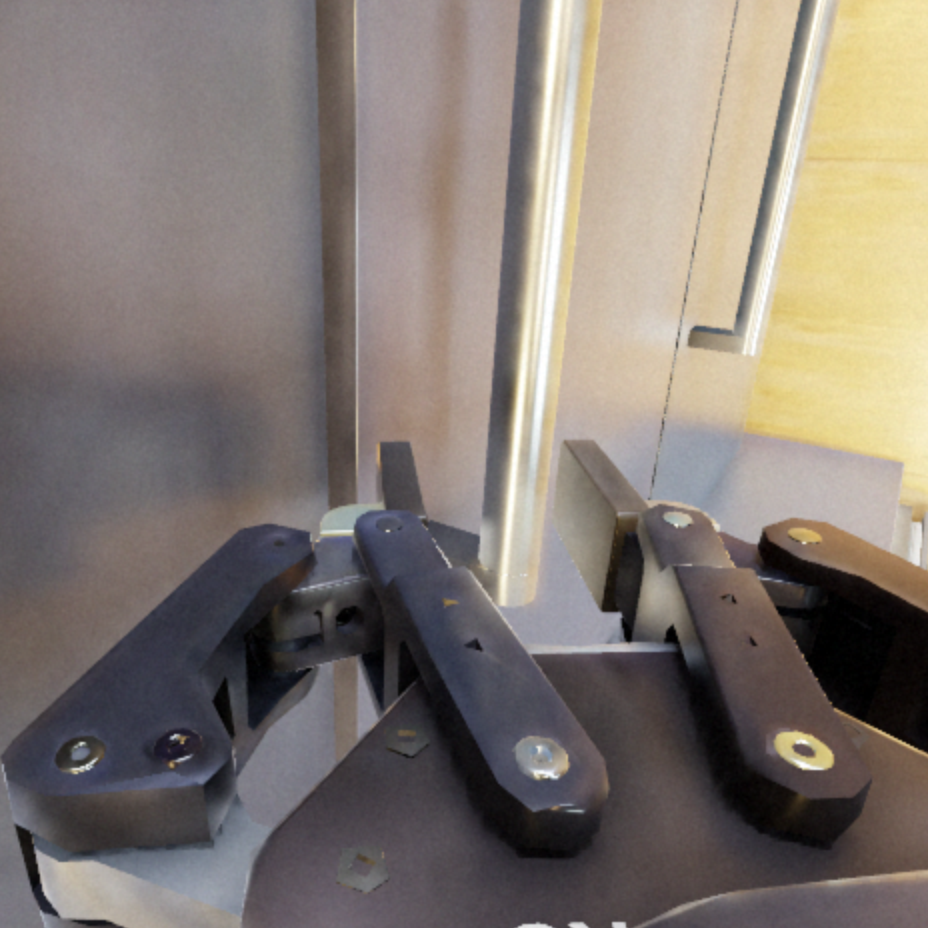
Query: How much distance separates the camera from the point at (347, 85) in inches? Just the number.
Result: 5.9
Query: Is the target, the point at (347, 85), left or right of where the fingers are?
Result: left
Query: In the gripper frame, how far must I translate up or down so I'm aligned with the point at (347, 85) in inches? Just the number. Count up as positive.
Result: +3.2
